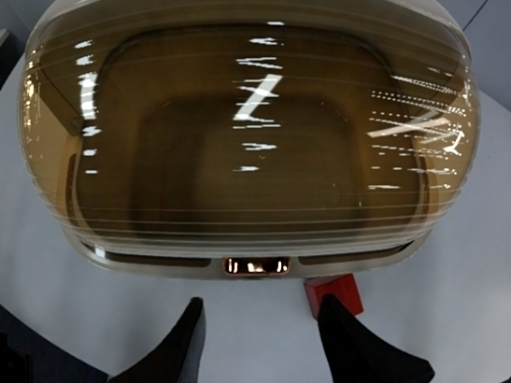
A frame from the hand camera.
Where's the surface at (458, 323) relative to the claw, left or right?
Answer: right
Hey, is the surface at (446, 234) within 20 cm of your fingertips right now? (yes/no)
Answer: No.
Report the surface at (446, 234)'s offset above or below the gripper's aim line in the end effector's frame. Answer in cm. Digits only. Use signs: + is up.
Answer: -6.9
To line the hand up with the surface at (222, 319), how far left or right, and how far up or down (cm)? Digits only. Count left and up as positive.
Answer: (3.5, -14.2)
